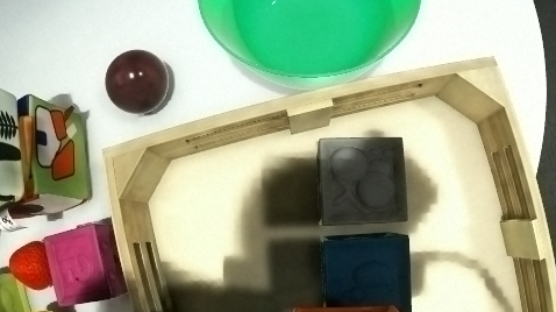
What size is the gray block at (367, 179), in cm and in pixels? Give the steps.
True size ≈ 5.5 cm
Opposite edges: (317, 182), (405, 178)
Size in the image = √((405 − 317)² + (182 − 178)²) = 88 px
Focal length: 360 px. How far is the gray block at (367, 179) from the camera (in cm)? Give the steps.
Depth = focal length × true size ÷ size in the image = 360 × 5.5 ÷ 88 = 22.5 cm
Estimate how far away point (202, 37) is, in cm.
29.1
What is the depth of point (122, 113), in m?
0.278
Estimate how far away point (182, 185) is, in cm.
26.7
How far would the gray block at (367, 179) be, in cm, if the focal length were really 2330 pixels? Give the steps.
Depth = focal length × true size ÷ size in the image = 2330 × 5.5 ÷ 88 = 145.6 cm
